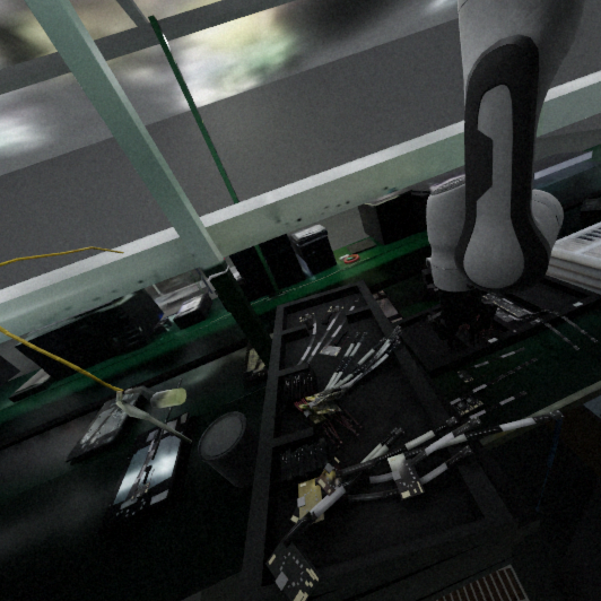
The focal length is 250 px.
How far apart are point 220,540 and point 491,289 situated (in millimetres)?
633

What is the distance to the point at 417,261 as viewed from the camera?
1145 millimetres

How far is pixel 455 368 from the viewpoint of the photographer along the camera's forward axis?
0.569 meters

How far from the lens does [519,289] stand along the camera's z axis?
0.880ft

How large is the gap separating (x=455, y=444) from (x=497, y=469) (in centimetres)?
7.1

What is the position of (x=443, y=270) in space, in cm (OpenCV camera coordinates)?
(25.7, -5.1, 40.3)

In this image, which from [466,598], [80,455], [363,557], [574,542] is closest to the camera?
[363,557]

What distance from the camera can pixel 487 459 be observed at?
0.252 m

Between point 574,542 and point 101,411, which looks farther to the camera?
point 101,411

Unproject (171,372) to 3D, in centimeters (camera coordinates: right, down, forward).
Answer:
(-49.1, 29.4, 112.5)

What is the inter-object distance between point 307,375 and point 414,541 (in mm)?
227

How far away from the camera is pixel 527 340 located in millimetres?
547

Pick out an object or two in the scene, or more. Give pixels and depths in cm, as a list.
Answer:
- black tray [375, 392]: 34.1 cm
- round canister [226, 455]: 50.5 cm

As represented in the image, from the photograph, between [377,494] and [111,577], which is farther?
[111,577]

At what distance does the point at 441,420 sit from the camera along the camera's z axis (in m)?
0.253

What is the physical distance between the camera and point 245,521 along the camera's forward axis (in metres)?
0.507

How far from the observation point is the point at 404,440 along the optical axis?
0.894 ft

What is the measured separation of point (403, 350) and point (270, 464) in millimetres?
227
